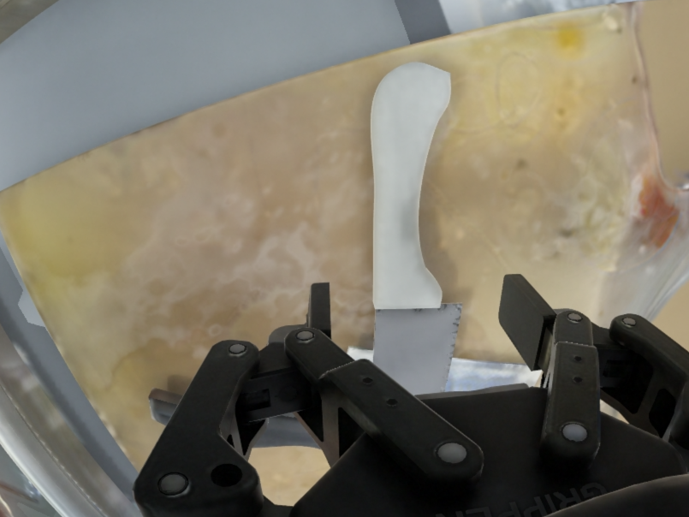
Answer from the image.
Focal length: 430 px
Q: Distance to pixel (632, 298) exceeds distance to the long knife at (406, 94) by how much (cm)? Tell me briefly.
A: Relative to the long knife at (406, 94), pixel (632, 298) is further back by 8 cm.
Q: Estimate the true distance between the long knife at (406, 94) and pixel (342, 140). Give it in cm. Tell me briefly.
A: distance from the long knife at (406, 94) to pixel (342, 140) is roughly 5 cm
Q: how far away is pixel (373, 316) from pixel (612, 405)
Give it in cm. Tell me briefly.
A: The actual distance between pixel (612, 405) and pixel (373, 316) is close to 16 cm.
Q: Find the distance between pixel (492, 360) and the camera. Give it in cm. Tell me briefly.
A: From the lens, pixel (492, 360) is about 28 cm away.
